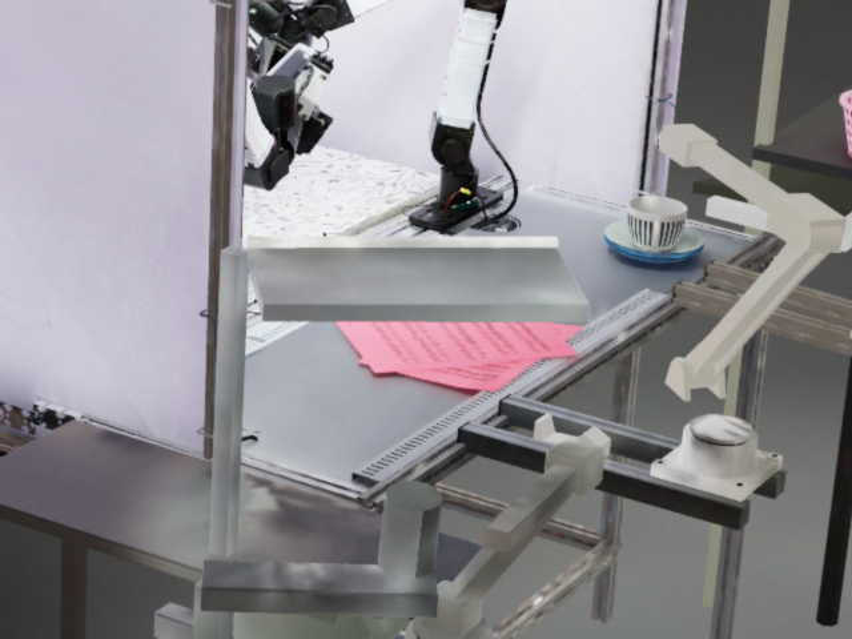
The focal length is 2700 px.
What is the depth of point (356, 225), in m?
4.248
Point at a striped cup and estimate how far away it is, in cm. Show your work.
Location: (646, 213)
Edges: (627, 222), (685, 222)
Size in pixels = 685 - 627 = 58 px
Physical size ~ 9.0 cm
Distance from the camera = focal length * physical size / size in pixels = 2700 * 9.0 / 58 = 419.0 cm
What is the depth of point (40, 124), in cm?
338.0
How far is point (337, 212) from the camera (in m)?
4.296
